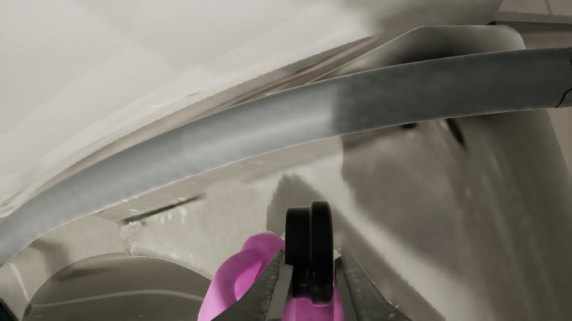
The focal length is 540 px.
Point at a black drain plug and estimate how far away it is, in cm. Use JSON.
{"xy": [310, 260], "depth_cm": 12.6}
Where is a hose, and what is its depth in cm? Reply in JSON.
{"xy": [194, 149], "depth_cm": 14.0}
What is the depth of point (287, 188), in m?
0.20
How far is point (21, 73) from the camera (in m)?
0.09
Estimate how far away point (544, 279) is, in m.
0.14
